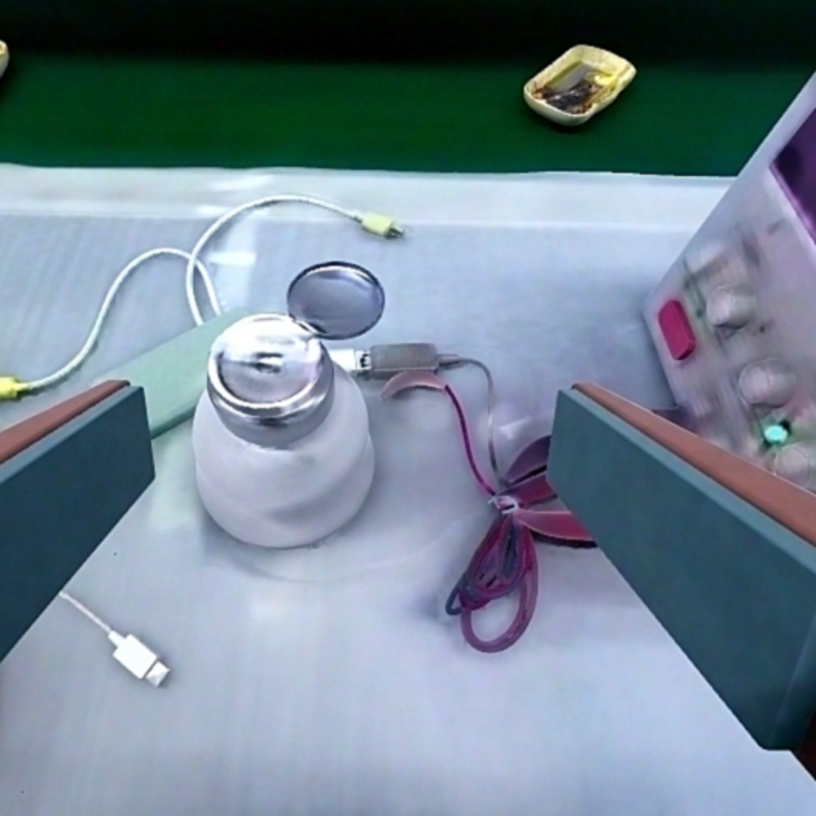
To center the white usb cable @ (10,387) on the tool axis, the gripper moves 0.184 metres to the left and 0.038 metres down.
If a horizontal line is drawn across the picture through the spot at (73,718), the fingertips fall above it.
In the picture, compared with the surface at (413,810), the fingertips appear higher.
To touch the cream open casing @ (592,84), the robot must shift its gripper 0.189 metres to the right, 0.153 metres up and 0.363 metres forward.
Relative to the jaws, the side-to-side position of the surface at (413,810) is 0.023 metres to the right.
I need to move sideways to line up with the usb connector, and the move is 0.013 metres to the right.
